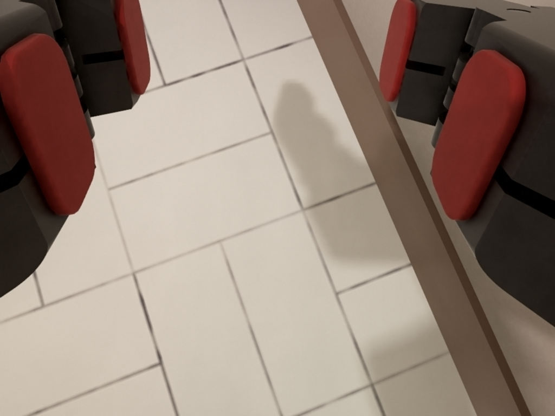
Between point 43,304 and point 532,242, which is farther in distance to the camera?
point 43,304

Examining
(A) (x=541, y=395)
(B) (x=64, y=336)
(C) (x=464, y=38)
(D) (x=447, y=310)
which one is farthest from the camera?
(B) (x=64, y=336)

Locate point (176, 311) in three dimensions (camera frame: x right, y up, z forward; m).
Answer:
(-0.109, -0.112, 0.384)

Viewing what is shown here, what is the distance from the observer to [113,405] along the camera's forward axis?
36.6 centimetres

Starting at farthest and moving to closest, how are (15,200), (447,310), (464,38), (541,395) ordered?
(447,310) → (541,395) → (464,38) → (15,200)

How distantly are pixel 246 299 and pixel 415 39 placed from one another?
321 millimetres

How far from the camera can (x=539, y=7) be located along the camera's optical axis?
0.101 m

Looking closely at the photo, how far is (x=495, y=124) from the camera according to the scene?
6.6 cm

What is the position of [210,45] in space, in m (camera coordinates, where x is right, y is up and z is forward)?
(-0.083, 0.201, 0.438)

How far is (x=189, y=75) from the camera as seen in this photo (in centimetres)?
43.1

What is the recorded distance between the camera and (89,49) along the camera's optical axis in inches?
4.44

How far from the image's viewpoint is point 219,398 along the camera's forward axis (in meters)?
0.370

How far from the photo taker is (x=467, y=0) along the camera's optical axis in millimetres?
119

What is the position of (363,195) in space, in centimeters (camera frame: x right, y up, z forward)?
(10.0, 1.5, 41.0)

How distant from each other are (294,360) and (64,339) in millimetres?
245

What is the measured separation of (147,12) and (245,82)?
0.509 feet

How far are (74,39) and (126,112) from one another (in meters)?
0.338

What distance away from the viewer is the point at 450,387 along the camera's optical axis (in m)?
0.377

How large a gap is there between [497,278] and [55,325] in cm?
43.0

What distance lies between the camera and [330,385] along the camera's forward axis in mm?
374

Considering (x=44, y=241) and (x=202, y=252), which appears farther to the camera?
(x=202, y=252)

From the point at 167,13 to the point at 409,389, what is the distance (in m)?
0.520
